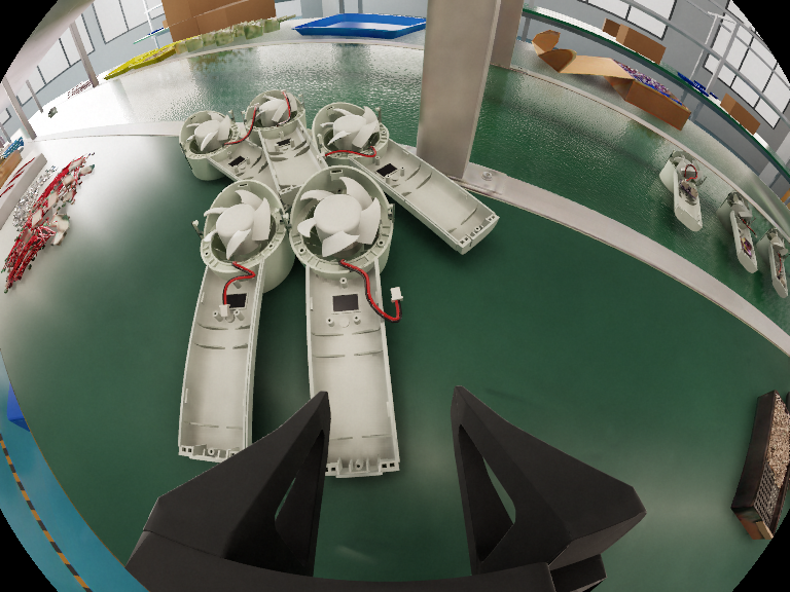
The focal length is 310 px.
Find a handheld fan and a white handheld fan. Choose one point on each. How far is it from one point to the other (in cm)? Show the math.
Handheld fan: at (356, 250), depth ~ 19.7 cm
White handheld fan: at (689, 218), depth ~ 22.6 cm
Offset across the image ~ 36.0 cm
Depth offset = 22.6 - 19.7 = 2.9 cm
Straight-line distance = sqrt(offset across the image**2 + depth offset**2) = sqrt(36.0**2 + 2.9**2) = 36.1 cm
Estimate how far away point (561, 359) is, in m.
0.18
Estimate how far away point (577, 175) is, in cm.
28.9
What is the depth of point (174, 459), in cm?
14.1
